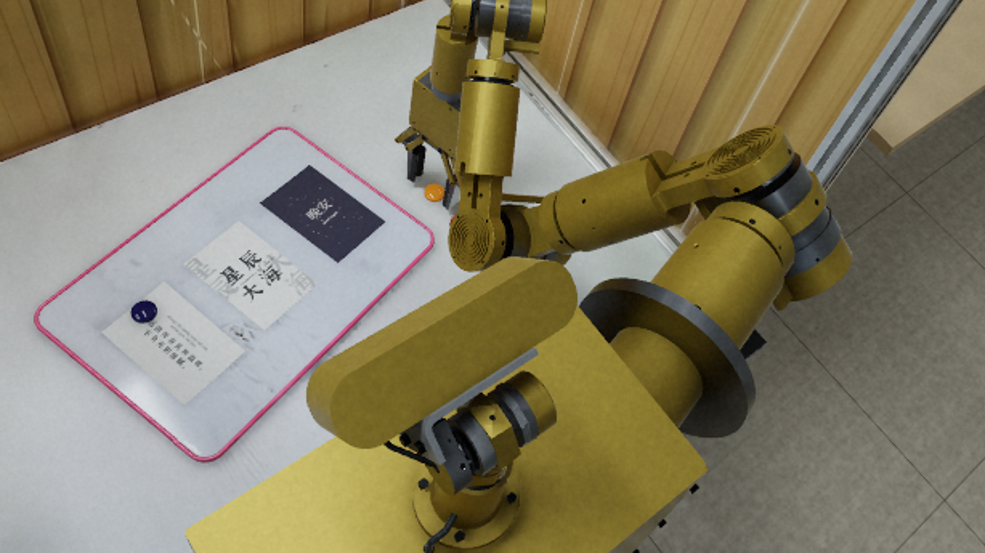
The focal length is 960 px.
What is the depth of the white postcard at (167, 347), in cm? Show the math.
Real size ~ 9.1 cm
Edges: (146, 371), (198, 312)
Size in the image = sqrt((198 - 146)**2 + (371 - 312)**2) = 79 px
Depth = focal length * real size / size in the image = 960 * 9.1 / 79 = 110.6 cm
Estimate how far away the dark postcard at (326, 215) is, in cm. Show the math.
Real size ~ 14.3 cm
Edges: (284, 184), (362, 242)
Size in the image = sqrt((362 - 284)**2 + (242 - 184)**2) = 97 px
Depth = focal length * real size / size in the image = 960 * 14.3 / 97 = 141.5 cm
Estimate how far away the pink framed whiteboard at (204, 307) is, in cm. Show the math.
Real size ~ 41.7 cm
Edges: (116, 395), (346, 168)
Size in the image = sqrt((346 - 116)**2 + (395 - 168)**2) = 323 px
Depth = focal length * real size / size in the image = 960 * 41.7 / 323 = 123.9 cm
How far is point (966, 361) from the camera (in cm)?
237.5
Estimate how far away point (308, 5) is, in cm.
146.9
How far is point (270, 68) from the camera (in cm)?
147.7
